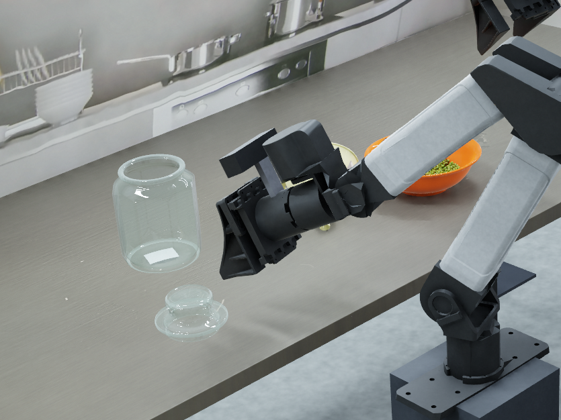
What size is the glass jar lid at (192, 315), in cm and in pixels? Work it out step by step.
True span ≈ 8.0 cm
Edges: (165, 297), (217, 332)
Apparent span = √((217 − 165)² + (332 − 297)²) = 63 px
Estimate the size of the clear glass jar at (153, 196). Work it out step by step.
True span ≈ 17.0 cm
Edges: (149, 155), (163, 272)
Apparent span = √((163 − 149)² + (272 − 155)²) = 118 px
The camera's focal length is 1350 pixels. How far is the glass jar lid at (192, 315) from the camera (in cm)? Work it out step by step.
Distance from the camera = focal length × true span ÷ apparent span = 1350 × 8.0 ÷ 63 = 171.4 cm
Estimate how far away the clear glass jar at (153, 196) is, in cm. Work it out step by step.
Distance from the camera = focal length × true span ÷ apparent span = 1350 × 17.0 ÷ 118 = 194.5 cm
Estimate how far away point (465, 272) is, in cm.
150.3
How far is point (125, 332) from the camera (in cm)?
175.9
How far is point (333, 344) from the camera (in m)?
3.096
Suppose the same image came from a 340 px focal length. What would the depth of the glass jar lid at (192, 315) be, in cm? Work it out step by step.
Distance from the camera = focal length × true span ÷ apparent span = 340 × 8.0 ÷ 63 = 43.2 cm
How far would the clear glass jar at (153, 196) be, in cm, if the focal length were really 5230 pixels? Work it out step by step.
Distance from the camera = focal length × true span ÷ apparent span = 5230 × 17.0 ÷ 118 = 753.5 cm
